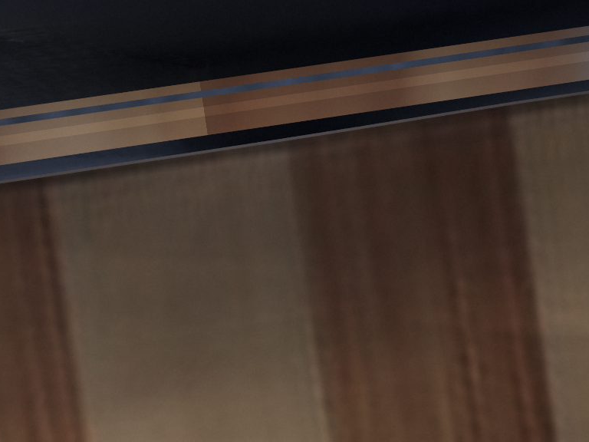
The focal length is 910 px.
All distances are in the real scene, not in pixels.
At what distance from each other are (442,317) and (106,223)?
0.045 m

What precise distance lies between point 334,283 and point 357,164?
1.6 centimetres

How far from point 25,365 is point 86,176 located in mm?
25

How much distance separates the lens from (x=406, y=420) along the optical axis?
0.119m

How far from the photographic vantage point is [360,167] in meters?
0.118

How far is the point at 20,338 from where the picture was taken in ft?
0.376

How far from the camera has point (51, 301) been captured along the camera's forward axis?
11.5 cm

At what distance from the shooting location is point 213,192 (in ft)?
0.382

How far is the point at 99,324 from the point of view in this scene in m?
0.116

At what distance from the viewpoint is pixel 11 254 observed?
0.115 m

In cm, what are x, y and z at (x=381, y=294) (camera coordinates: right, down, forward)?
(1.1, 1.0, 11.8)

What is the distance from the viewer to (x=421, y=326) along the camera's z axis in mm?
119

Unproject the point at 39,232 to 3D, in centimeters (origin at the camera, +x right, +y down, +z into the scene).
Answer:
(-3.3, 0.1, 11.5)

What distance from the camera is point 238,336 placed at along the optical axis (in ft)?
0.384

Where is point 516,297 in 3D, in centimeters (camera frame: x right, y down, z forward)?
(2.9, 1.0, 12.0)

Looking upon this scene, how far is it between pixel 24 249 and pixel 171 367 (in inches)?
0.95

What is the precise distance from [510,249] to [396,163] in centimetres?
1.9

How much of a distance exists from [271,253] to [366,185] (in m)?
0.015
